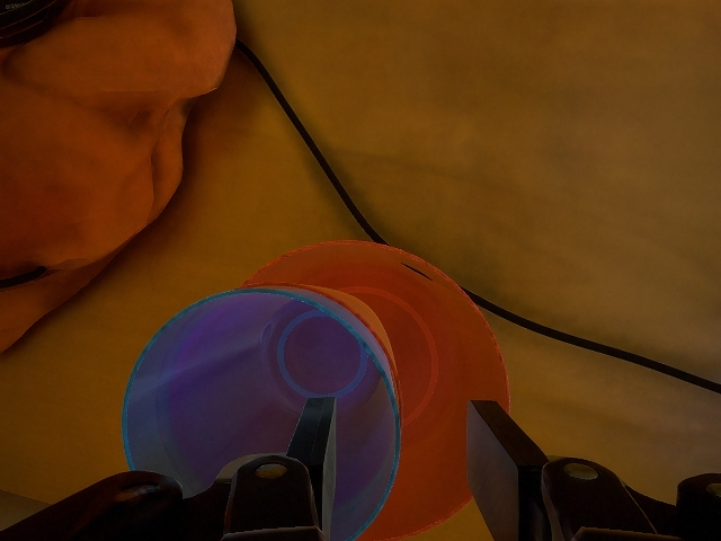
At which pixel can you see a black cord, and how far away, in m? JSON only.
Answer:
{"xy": [575, 342], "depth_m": 0.184}

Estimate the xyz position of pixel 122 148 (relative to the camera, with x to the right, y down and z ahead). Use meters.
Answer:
(-0.100, -0.051, 0.195)

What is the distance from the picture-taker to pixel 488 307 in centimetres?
19.1

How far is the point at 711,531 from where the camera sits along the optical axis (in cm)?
6.3

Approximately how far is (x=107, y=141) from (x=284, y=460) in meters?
0.168

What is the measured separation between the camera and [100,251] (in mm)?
208

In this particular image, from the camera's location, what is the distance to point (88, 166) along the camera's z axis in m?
0.185

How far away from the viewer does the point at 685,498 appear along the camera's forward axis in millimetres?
66

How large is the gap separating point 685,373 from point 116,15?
262mm

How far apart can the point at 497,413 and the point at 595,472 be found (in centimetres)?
3.4

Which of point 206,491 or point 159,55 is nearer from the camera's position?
point 206,491

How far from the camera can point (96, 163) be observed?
0.613 feet

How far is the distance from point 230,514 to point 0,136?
169 millimetres

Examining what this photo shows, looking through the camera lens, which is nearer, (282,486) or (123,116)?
(282,486)

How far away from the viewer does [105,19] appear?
177 millimetres

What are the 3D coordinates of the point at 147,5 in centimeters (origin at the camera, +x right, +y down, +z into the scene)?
(-8.8, -11.0, 19.3)

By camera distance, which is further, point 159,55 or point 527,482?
point 159,55

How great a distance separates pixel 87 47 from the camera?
0.560 ft
